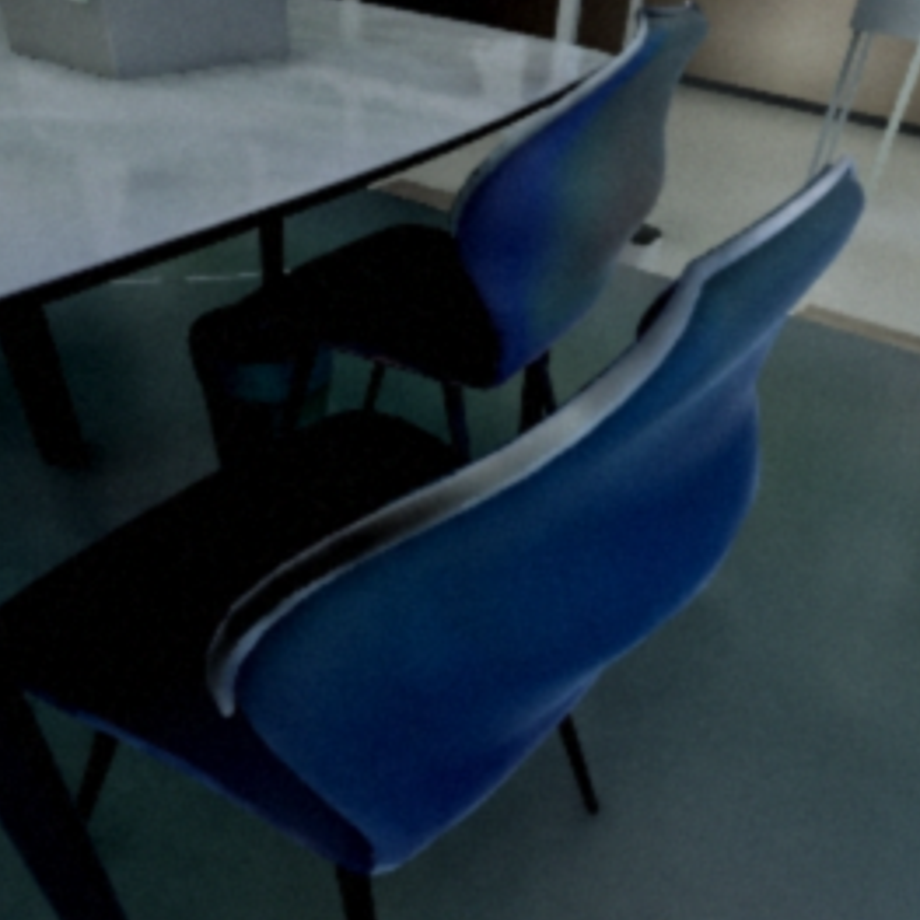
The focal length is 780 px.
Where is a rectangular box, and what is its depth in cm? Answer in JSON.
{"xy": [155, 12], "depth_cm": 69.7}
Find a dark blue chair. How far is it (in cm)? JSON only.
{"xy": [400, 659], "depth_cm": 33.3}
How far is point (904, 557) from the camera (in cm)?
148.8
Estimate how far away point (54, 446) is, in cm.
139.5
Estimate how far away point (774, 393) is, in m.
1.941
